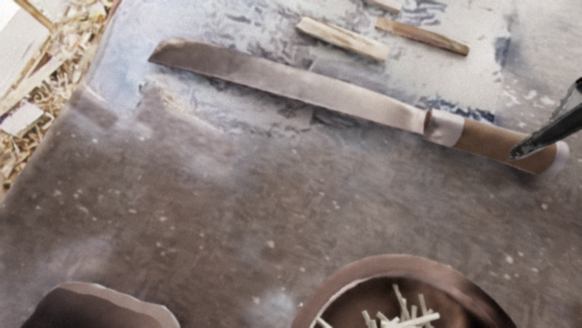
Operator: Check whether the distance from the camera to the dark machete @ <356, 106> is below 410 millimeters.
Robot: Yes.
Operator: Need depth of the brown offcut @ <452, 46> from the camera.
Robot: It's about 357 millimeters away.
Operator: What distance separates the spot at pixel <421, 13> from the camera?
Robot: It's 382 millimeters away.
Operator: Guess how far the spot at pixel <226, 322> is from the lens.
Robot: That's 254 millimeters.
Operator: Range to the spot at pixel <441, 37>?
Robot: Roughly 359 millimeters from the viewpoint.
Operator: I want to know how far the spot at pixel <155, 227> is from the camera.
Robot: Around 279 millimeters.
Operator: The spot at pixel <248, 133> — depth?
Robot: 313 millimeters.
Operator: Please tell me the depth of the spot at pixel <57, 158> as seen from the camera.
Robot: It's roughly 299 millimeters from the lens.
